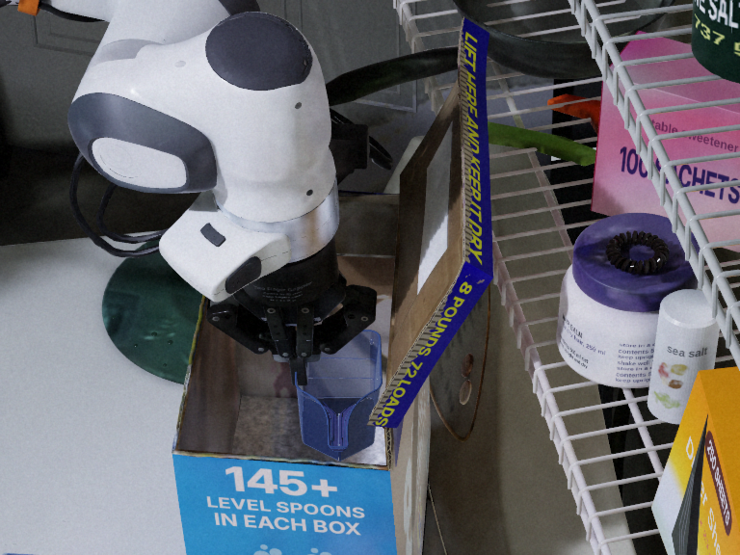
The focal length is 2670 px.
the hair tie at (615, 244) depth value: 1.8 meters
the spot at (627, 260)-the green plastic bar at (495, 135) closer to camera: the spot at (627, 260)
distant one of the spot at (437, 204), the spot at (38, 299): the spot at (38, 299)
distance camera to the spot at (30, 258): 2.5 meters
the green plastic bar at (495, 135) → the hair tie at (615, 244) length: 0.3 meters
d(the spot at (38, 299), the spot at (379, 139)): 1.6 meters
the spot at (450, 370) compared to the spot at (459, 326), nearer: the spot at (459, 326)
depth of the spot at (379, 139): 4.0 meters
